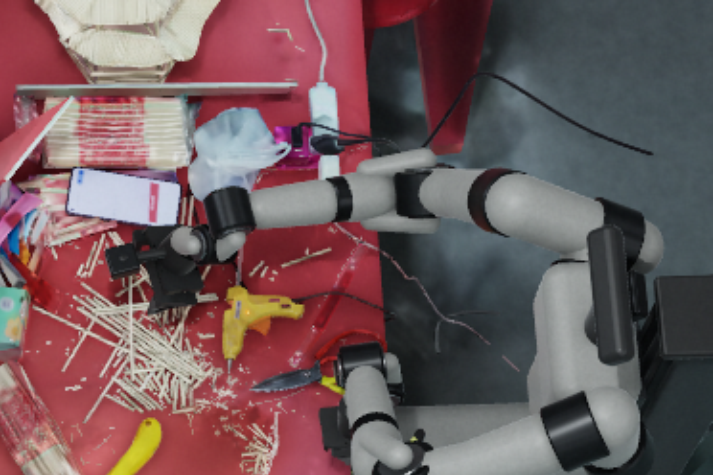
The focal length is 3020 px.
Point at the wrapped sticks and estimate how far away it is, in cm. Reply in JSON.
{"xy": [41, 464], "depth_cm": 425.0}
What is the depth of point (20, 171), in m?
4.446
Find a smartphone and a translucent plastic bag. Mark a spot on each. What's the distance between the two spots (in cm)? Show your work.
Smartphone: pixel (119, 200), depth ~ 441.1 cm
Translucent plastic bag: pixel (221, 156), depth ~ 440.2 cm
Offset across the image ~ 16.2 cm
Depth offset = 441.1 - 440.2 = 0.9 cm
Distance = sqrt(offset across the image**2 + depth offset**2) = sqrt(16.2**2 + 0.9**2) = 16.2 cm
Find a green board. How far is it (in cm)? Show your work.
Pixel: (135, 89)
Edges: (17, 92), (292, 89)
Size in pixels = sqrt((292 - 17)**2 + (92 - 89)**2) = 275 px
True size ~ 40.2 cm
Distance = focal length * true size / size in pixels = 3020 * 40.2 / 275 = 441.5 cm
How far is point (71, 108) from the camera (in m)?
4.410
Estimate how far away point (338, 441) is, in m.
4.197
